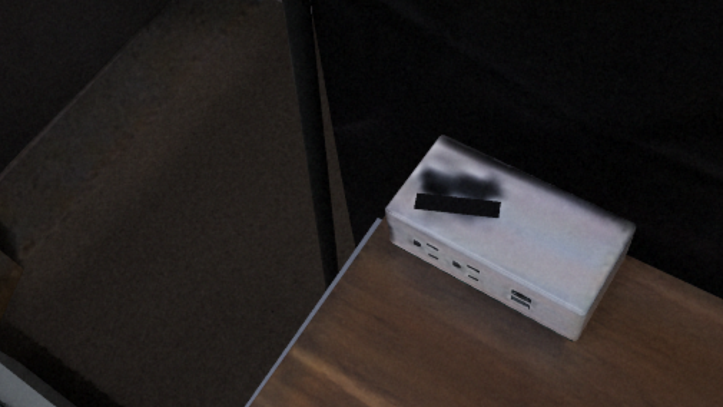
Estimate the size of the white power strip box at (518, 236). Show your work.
Physical span ≈ 14.1 cm
Edge pixels: (409, 177), (608, 285)
Span in pixels = √((608 − 409)² + (285 − 177)²) = 226 px
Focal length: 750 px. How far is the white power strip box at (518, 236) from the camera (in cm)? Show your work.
Depth = focal length × physical span / span in pixels = 750 × 14.1 / 226 = 46.8 cm
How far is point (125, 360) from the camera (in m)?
1.460
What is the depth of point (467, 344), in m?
0.483
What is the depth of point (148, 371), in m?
1.442
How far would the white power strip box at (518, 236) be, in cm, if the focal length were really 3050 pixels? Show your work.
Depth = focal length × physical span / span in pixels = 3050 × 14.1 / 226 = 190.3 cm
